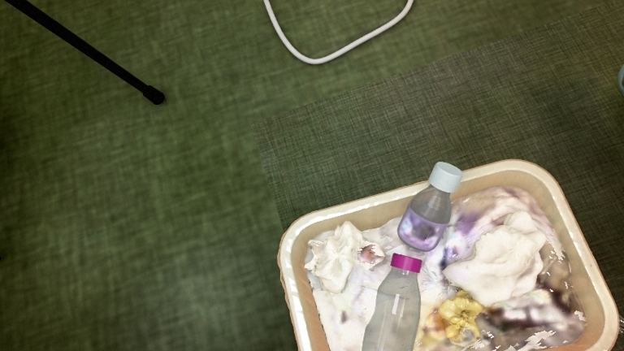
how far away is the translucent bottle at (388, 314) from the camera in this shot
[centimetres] 58.6 cm.
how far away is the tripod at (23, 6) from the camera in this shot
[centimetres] 80.0 cm.
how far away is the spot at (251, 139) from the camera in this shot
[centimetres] 108.5 cm.
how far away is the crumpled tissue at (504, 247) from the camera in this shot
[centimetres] 56.0 cm.
